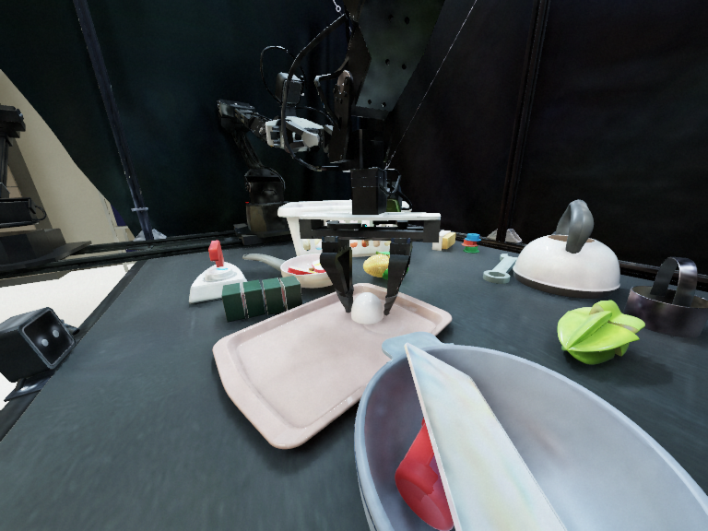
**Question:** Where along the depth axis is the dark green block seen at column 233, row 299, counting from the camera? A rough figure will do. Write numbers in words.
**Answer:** Twenty-nine centimetres

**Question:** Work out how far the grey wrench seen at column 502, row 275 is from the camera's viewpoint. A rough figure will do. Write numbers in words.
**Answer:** Forty centimetres

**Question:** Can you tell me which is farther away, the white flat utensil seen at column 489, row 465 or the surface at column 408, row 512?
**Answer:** The surface at column 408, row 512

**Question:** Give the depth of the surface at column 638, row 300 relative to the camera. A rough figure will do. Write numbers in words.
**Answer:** Twenty-six centimetres

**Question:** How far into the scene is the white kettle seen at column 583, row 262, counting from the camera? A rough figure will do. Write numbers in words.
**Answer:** Thirty-two centimetres

